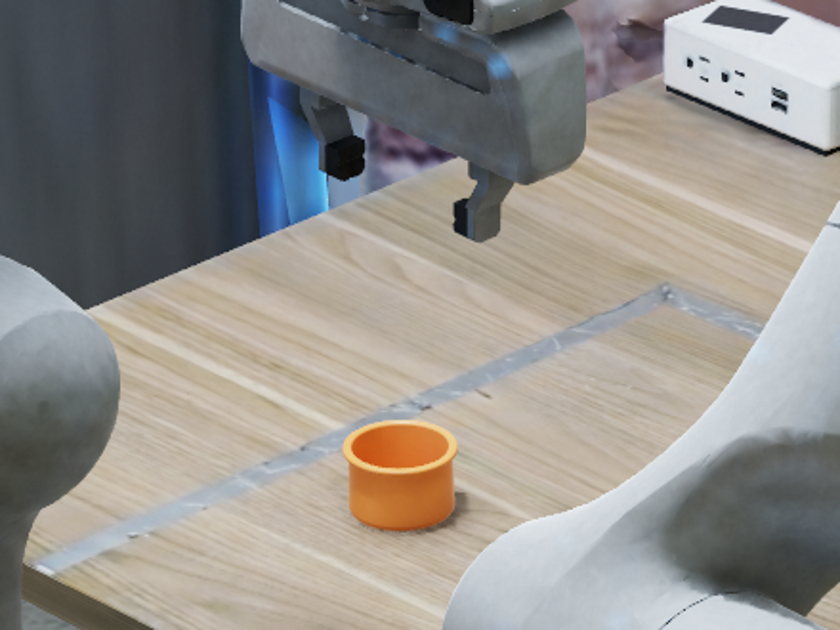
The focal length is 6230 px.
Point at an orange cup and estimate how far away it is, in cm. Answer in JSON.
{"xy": [411, 478], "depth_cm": 328.5}
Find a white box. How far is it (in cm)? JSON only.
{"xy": [829, 98], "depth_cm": 370.0}
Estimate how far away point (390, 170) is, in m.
4.050
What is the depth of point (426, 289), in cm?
355.5
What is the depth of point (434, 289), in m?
3.555
